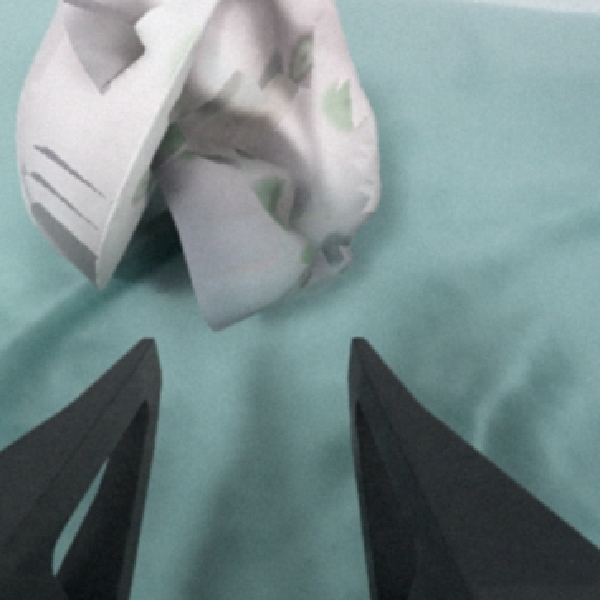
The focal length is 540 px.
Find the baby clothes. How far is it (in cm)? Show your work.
Pixel: (273, 104)
Opposite edges: (16, 123), (376, 123)
Size in pixels = 376 − 16 = 360 px
Physical size ≈ 10.8 cm
Distance = focal length × physical size / size in pixels = 540 × 10.8 / 360 = 16.2 cm
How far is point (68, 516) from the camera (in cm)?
8.2
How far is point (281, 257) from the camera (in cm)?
15.5
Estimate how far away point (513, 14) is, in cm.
33.6
